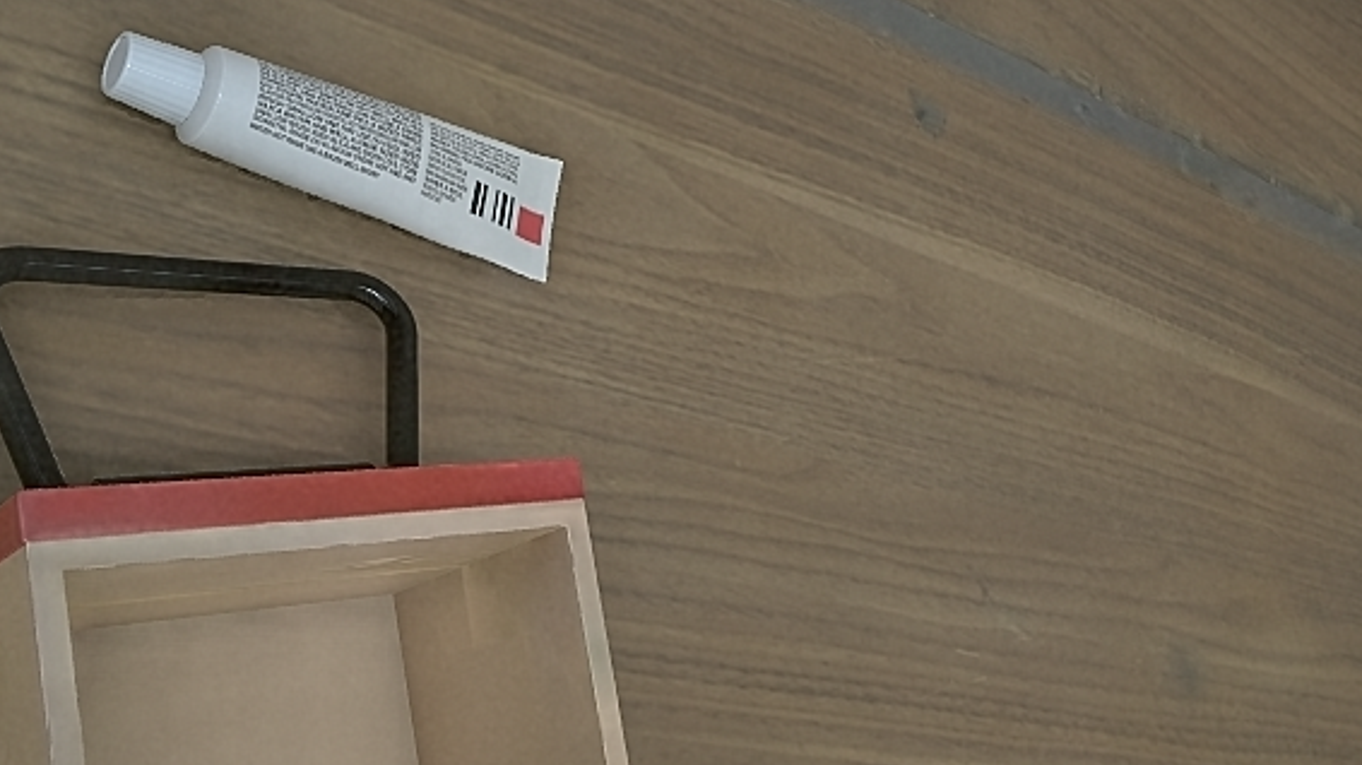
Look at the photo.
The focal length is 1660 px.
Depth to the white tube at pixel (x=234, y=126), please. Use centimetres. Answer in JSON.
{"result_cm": 39.5}
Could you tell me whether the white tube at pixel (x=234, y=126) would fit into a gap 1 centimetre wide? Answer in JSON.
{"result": false}
